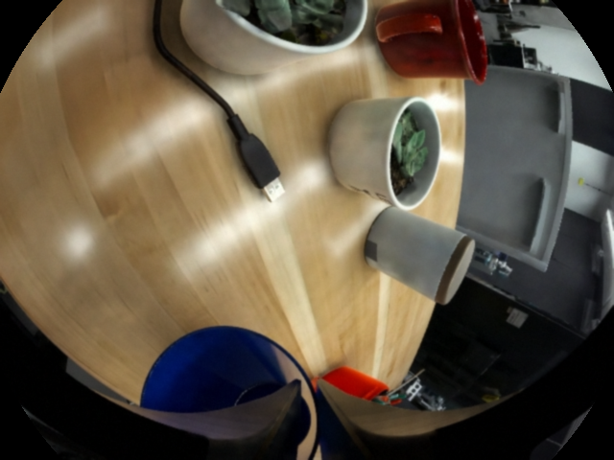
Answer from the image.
**Which would the camera see as farther away: the cylinder at column 409, row 241 or the black cable at column 250, row 161?**
cylinder

**Which would the camera see as farther away: pixel column 507, row 165 or the red mug at column 446, row 42?**
pixel column 507, row 165

**Which would the camera see as farther away: pixel column 475, row 190 or pixel column 453, row 13?**
pixel column 475, row 190

